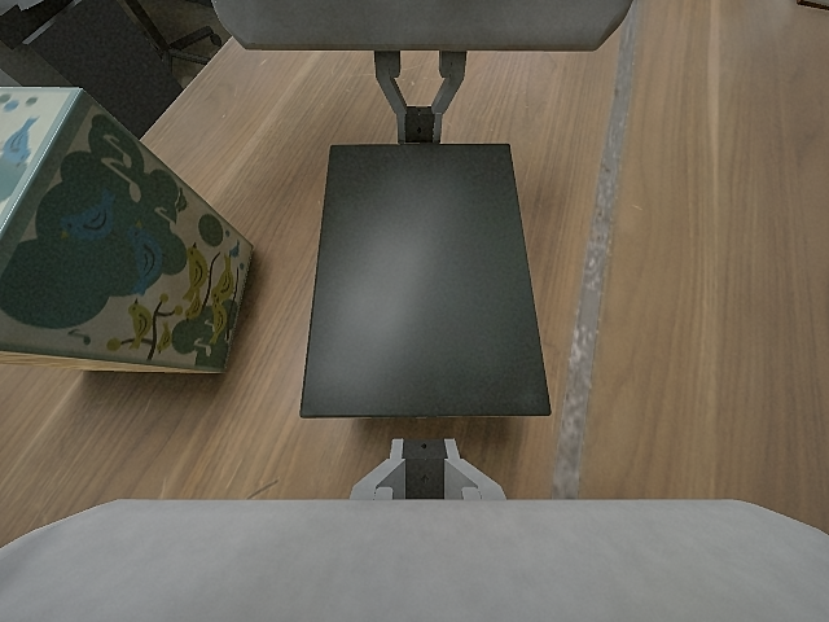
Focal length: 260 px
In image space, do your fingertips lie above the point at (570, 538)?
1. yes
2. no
1. yes
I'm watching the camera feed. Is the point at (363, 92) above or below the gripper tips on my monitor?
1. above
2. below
1. above
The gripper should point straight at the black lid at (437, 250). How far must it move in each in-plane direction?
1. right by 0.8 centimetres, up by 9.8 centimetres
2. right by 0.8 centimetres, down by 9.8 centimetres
1. right by 0.8 centimetres, up by 9.8 centimetres
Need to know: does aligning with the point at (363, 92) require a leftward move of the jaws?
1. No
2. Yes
2. Yes
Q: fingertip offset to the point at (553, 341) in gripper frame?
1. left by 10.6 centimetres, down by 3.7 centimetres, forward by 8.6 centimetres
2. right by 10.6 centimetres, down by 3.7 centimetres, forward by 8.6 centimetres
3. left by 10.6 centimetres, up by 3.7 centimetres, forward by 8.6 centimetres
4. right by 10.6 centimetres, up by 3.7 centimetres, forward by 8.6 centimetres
4. right by 10.6 centimetres, up by 3.7 centimetres, forward by 8.6 centimetres
